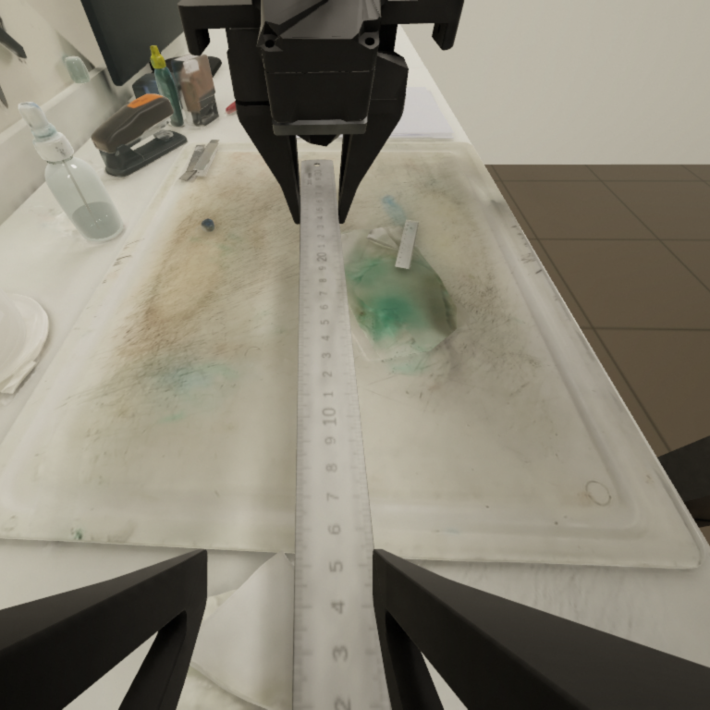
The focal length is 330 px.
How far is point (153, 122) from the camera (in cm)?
44.2
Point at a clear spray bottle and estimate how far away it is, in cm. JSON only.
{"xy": [77, 195], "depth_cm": 30.8}
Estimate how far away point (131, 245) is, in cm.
33.3
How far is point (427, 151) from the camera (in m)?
0.45
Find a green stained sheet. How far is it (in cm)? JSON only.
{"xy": [390, 303], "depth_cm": 27.7}
